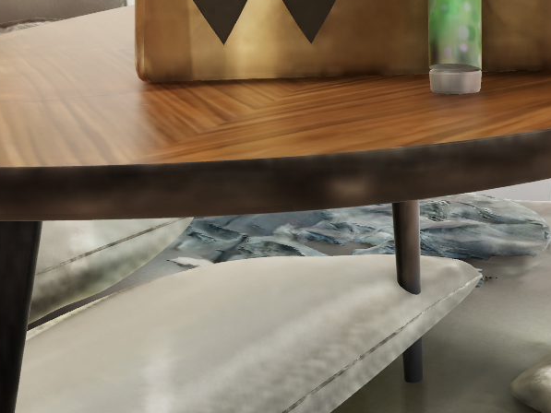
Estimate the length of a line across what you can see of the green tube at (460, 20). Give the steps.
Actual size ≈ 1.8 cm
Opposite edges: (428, 20), (480, 20)
Size in the image = 480 − 428 = 52 px
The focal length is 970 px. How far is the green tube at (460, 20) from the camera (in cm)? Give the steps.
Depth = focal length × actual size / size in the image = 970 × 1.8 / 52 = 33.6 cm
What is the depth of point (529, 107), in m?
0.314
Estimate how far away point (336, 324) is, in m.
0.911
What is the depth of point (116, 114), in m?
0.324
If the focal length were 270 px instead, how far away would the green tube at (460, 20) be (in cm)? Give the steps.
Depth = focal length × actual size / size in the image = 270 × 1.8 / 52 = 9.3 cm
